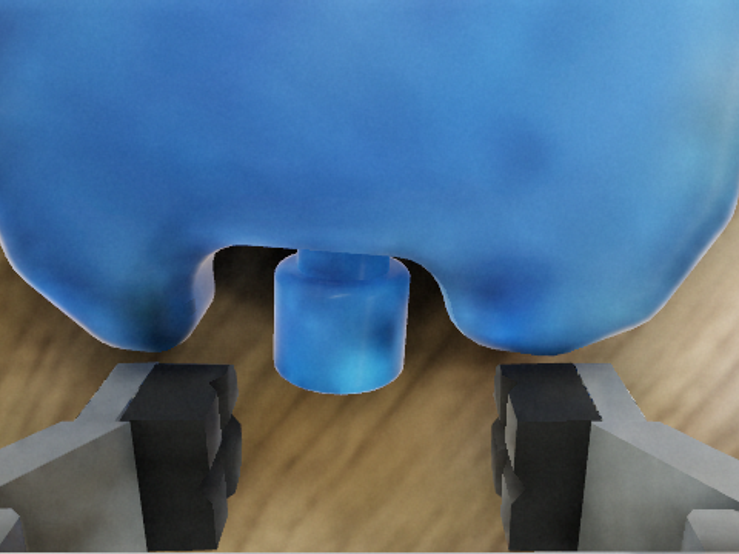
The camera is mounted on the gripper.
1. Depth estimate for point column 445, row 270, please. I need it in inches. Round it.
I'd estimate 3 in.
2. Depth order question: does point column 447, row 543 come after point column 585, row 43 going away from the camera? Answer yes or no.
yes
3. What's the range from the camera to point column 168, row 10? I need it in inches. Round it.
Maybe 3 in.
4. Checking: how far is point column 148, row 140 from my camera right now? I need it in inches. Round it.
Its depth is about 3 in.
